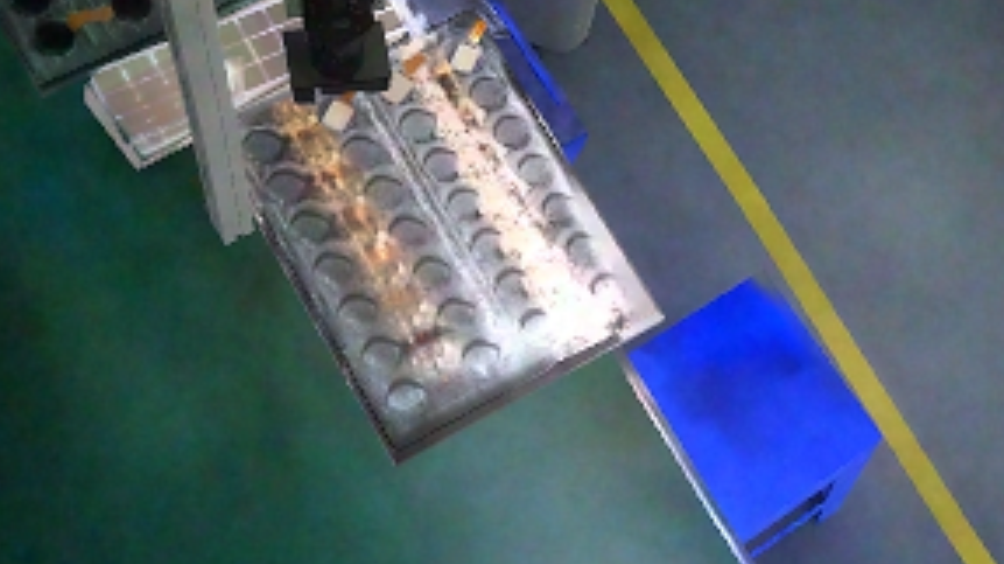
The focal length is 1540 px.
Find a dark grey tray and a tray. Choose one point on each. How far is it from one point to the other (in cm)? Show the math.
Dark grey tray: pixel (15, 29), depth ≈ 164.6 cm
Tray: pixel (467, 236), depth ≈ 165.6 cm
Difference in the image plane ≈ 53.0 cm
Depth difference = 165.6 - 164.6 = 1.0 cm
Straight-line distance = √(difference in the image plane² + depth difference²) = √(53.0² + 1.0²) = 53.0 cm
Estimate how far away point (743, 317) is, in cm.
201.9
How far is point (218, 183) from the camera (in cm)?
147.5
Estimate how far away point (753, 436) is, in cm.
196.9
